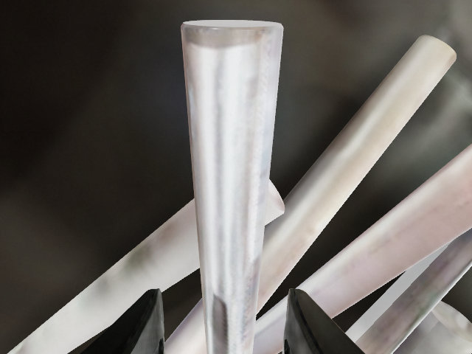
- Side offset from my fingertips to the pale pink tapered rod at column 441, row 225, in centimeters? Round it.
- 7 centimeters to the right
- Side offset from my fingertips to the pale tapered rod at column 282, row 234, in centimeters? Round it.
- 2 centimeters to the right
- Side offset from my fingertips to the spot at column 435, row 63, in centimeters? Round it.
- 6 centimeters to the right
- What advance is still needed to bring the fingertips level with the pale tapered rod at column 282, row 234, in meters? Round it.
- 0.04 meters
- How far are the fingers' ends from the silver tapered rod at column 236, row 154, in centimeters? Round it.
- 4 centimeters
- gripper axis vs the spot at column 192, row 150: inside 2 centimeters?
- no
